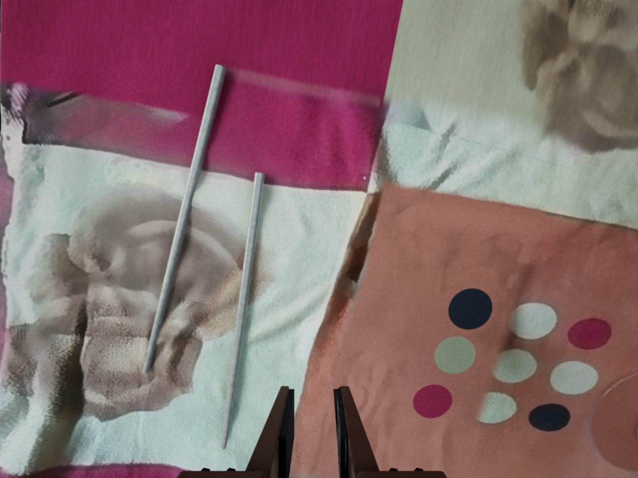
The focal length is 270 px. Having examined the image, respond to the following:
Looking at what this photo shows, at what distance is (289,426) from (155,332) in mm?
158

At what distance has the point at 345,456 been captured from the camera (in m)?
0.106

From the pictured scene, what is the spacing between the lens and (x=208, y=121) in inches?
7.47

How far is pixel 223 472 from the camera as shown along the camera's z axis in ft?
0.268

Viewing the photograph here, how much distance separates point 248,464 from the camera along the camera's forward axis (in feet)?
0.299

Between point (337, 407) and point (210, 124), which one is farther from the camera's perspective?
point (210, 124)

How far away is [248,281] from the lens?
0.695 feet

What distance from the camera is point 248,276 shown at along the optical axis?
0.690 ft

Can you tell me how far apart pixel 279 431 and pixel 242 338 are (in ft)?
0.412

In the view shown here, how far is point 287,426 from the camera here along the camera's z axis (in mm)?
112

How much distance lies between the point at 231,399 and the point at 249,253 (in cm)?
13.1

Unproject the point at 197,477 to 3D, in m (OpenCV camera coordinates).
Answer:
(-0.036, 0.071, 0.080)

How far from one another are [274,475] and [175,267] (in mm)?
163

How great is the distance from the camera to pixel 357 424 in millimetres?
111

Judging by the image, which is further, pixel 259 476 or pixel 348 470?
pixel 348 470

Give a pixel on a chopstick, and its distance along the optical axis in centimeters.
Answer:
(229, 402), 23.0 centimeters

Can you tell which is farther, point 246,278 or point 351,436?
point 246,278

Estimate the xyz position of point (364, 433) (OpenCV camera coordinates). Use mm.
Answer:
(18, 77, 106)
